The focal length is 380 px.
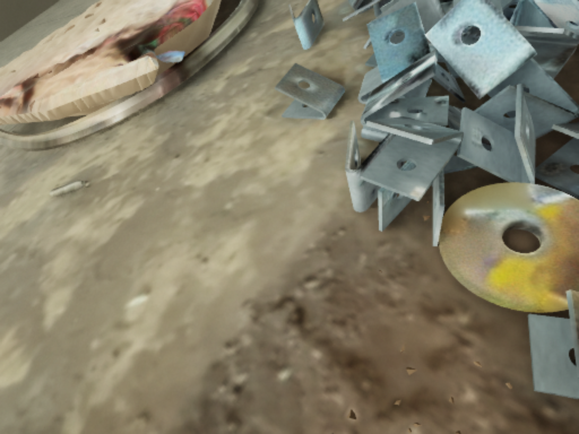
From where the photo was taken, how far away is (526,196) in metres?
0.179

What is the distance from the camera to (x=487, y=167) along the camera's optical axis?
0.597ft

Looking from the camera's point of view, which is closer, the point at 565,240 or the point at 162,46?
the point at 565,240

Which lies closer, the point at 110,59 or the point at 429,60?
the point at 429,60

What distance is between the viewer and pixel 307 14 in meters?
0.338

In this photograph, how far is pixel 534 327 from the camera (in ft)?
0.480

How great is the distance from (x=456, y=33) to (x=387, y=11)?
0.240 feet

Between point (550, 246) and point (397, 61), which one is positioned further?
point (397, 61)

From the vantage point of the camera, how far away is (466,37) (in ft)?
0.657

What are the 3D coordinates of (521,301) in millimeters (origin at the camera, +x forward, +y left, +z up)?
(151, -93, -34)

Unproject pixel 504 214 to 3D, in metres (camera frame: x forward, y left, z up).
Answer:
(0.176, -0.101, 0.001)

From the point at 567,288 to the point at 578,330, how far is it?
0.037 metres

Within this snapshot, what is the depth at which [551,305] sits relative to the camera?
5.82 inches

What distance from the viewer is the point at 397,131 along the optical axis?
14.9 centimetres

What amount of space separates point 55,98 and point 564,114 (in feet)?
1.452

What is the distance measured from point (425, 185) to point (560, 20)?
172 millimetres

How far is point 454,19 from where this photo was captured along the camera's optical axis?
0.181 m

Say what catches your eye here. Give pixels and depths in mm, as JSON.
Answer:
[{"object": "open bracket", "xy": [495, 61], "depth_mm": 175}]
